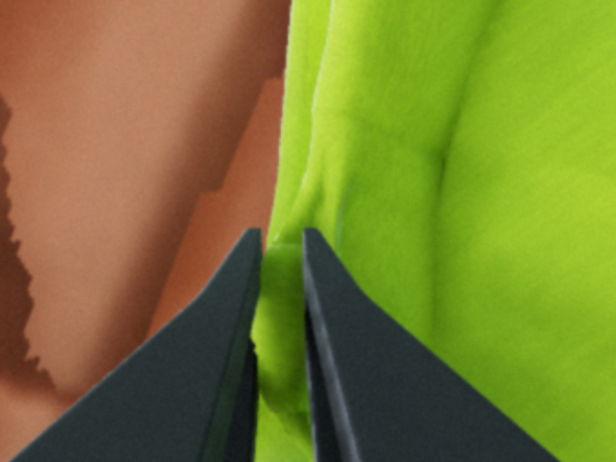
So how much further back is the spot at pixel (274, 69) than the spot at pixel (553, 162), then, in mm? My estimate is 67 mm.
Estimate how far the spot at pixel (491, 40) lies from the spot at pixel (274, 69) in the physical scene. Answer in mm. About 85 mm, straight-line.
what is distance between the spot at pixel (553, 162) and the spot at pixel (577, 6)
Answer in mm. About 46 mm.
